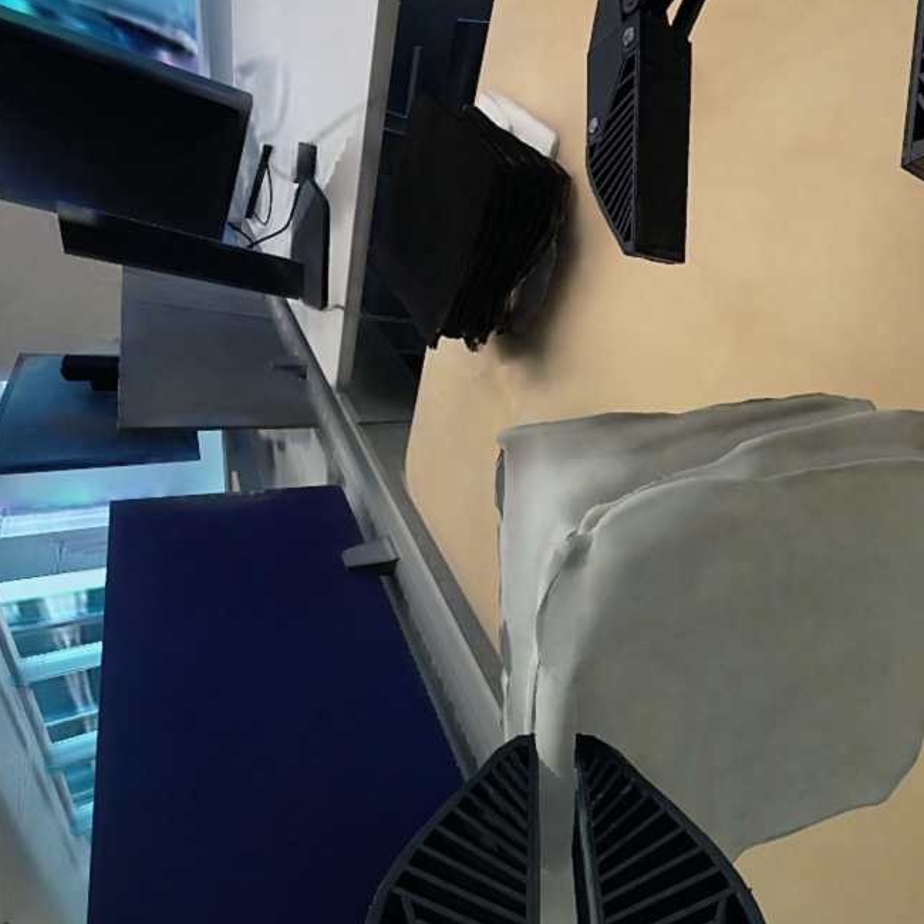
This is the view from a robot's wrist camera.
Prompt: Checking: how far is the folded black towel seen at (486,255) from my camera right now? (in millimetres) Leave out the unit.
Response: 426

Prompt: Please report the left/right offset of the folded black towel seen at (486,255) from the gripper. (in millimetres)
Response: 48 to the left

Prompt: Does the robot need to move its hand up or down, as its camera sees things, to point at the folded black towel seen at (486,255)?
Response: up

